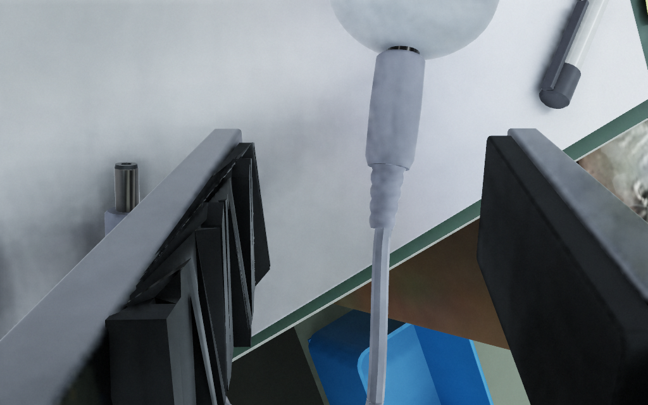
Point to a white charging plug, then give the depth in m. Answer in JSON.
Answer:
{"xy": [393, 118], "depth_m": 0.124}

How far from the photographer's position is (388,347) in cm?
110.7

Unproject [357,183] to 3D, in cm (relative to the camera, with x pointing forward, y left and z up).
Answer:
(19.1, -1.1, 0.6)

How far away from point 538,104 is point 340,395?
838mm

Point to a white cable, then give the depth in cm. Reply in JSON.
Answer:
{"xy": [378, 313], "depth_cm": 12.2}

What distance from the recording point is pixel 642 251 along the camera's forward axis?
4.9 cm

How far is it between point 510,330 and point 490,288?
11mm

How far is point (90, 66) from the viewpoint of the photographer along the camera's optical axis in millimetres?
151

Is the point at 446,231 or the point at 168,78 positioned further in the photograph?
the point at 446,231

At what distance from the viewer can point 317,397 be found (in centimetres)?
103.2

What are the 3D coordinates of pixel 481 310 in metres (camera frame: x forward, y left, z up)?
(0.676, -0.175, -0.119)

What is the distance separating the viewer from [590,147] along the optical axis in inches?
9.94

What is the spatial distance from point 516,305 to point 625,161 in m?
0.508

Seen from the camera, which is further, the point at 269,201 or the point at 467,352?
the point at 467,352

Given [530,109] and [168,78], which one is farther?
[530,109]

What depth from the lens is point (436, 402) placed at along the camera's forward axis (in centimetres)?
116.2

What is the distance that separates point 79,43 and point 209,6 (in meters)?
0.036

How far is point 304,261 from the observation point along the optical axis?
7.13 inches

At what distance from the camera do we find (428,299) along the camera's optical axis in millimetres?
755

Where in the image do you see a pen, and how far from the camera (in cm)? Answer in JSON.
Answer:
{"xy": [554, 97], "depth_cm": 22.8}
